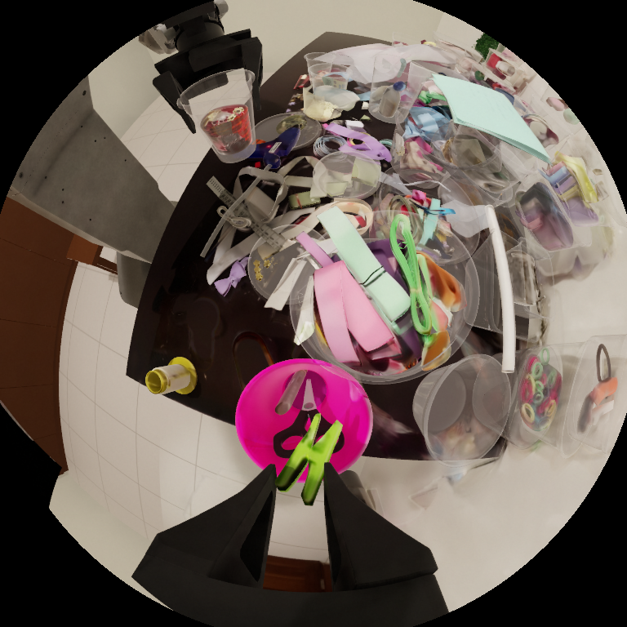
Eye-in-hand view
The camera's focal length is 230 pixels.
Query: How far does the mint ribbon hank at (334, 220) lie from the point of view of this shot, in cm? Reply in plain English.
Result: From the lens, the mint ribbon hank at (334, 220) is about 19.8 cm away.
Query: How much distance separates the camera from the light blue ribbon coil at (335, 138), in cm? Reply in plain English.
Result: The camera is separated from the light blue ribbon coil at (335, 138) by 33.8 cm.
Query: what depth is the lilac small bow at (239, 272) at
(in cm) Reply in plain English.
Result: The camera is separated from the lilac small bow at (239, 272) by 30.3 cm.
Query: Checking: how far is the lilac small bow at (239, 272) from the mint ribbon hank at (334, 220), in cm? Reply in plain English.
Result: The actual distance between the lilac small bow at (239, 272) and the mint ribbon hank at (334, 220) is close to 16.5 cm.
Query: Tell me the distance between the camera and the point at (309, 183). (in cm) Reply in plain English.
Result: The point at (309, 183) has a depth from the camera of 33.0 cm.
